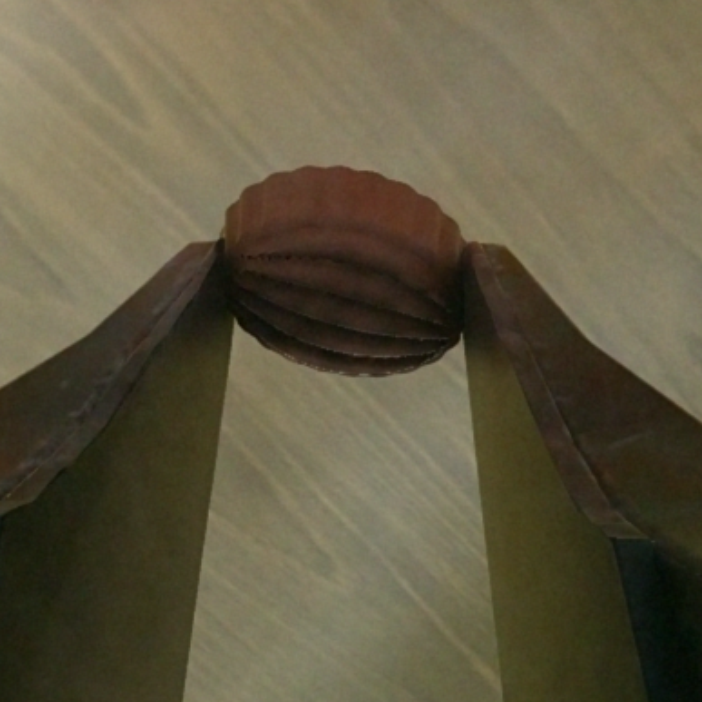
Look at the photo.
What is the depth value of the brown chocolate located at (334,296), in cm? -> 13.8 centimeters
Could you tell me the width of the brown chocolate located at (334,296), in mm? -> 32 millimeters
